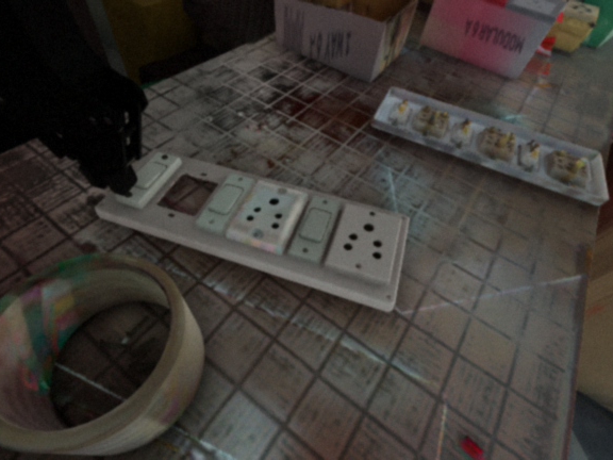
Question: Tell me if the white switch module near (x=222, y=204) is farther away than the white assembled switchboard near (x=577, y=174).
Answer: No

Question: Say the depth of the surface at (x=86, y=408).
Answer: 0.166 m

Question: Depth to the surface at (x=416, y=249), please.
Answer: 0.257 m

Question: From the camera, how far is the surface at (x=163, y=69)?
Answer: 1.079 m

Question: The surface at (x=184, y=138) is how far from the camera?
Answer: 0.304 m

